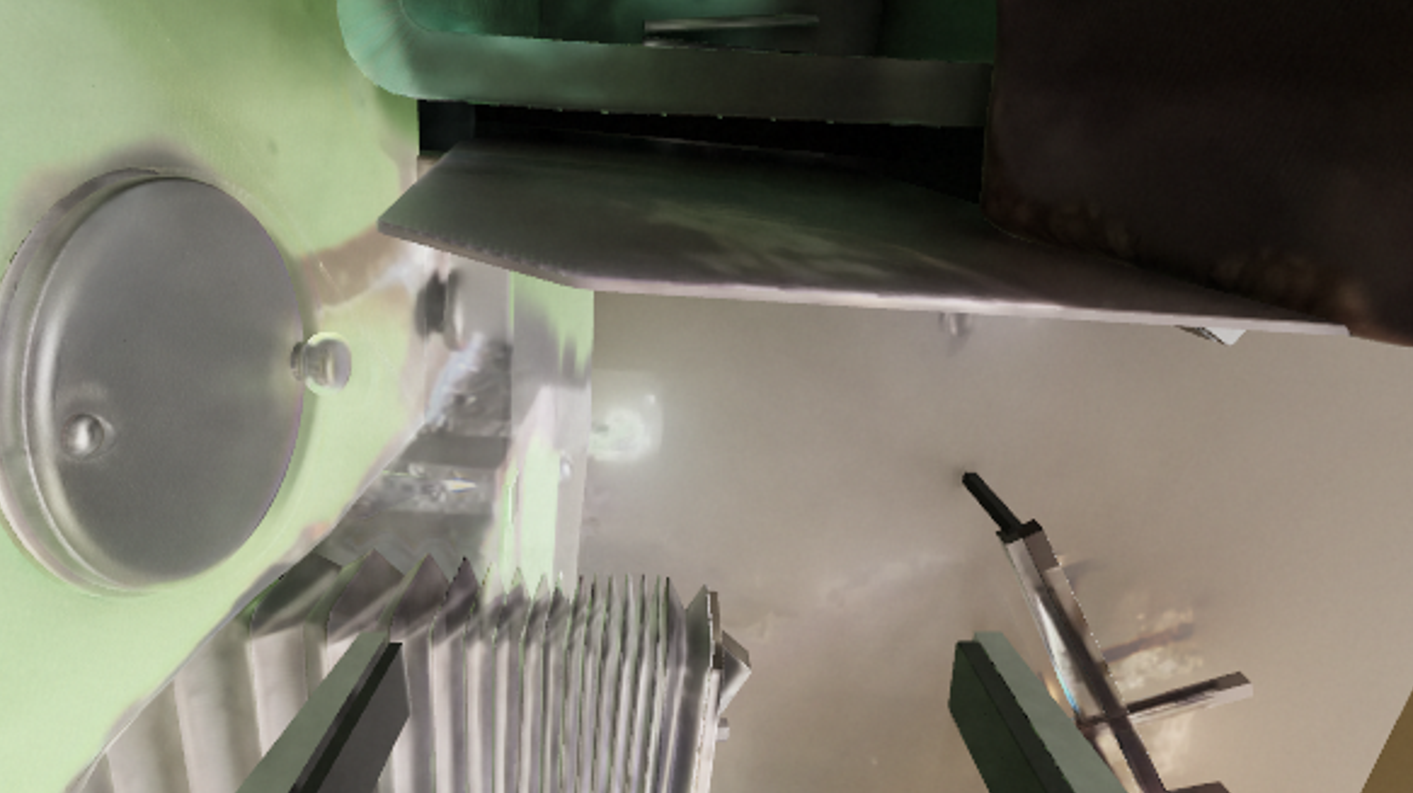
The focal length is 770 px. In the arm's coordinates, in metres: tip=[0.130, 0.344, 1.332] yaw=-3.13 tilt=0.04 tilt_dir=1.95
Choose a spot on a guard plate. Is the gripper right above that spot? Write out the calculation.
Guard plate: at (767, 243)
Spot straight below the gripper: (668, 178)
Gap right in the image ≈ 0.019 m
Gap up in the image ≈ 0.054 m (as if seen from straight overhead; perspective puts the point's pixel below the landing spot)
Image right, in the arm's axes = (cos(yaw), sin(yaw)) = (cos(-3.13), sin(-3.13)) = (-1.000, -0.012)
Image up, in the arm's axes = (-sin(yaw), cos(yaw)) = (0.012, -1.000)
Move = gap right × image right + gap up × image up = 0.019 × (-1.000, -0.012) + 0.054 × (0.012, -1.000) = (-0.018, -0.054) m
Goal = tip + move = (0.130, 0.344) + (-0.018, -0.054) = (0.112, 0.290) m
Length of the move = √((-0.018)² + (-0.054)²) = 0.057 m
Lined up (within 0.02 m)? 0.057 ≥ 0.02, so no
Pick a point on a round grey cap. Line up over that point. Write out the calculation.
Round grey cap: at (132, 284)
Spot straight below the gripper: (668, 178)
Gap right in the image ≈ -0.129 m
Gap up in the image ≈ 0.042 m (as if seen from straight overhead; perspective puts the point's pixel below the landing spot)
Image right, in the arm's axes = (cos(yaw), sin(yaw)) = (cos(-3.13), sin(-3.13)) = (-1.000, -0.012)
Image up, in the arm's axes = (-sin(yaw), cos(yaw)) = (0.012, -1.000)
Move = gap right × image right + gap up × image up = -0.129 × (-1.000, -0.012) + 0.042 × (0.012, -1.000) = (0.130, -0.040) m
Goal = tip + move = (0.130, 0.344) + (0.130, -0.040) = (0.260, 0.304) m
Length of the move = √(0.130² + (-0.040)²) = 0.136 m
Already lined up (within 0.02 m)? 0.136 ≥ 0.02, so no
